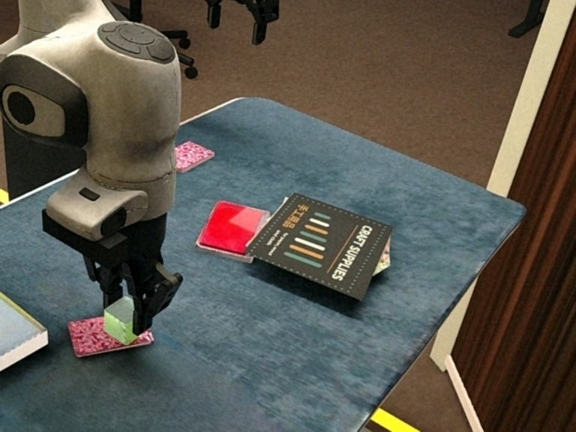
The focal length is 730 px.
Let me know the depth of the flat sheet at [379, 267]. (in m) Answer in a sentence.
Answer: The flat sheet at [379, 267] lies at roughly 1.026 meters from the camera.
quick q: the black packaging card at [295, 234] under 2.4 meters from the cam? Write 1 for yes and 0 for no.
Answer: 1
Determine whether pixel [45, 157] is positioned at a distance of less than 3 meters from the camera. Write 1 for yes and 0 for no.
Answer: 1
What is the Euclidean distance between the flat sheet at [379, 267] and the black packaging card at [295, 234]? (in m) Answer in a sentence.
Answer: The distance separating the flat sheet at [379, 267] and the black packaging card at [295, 234] is roughly 0.130 meters.
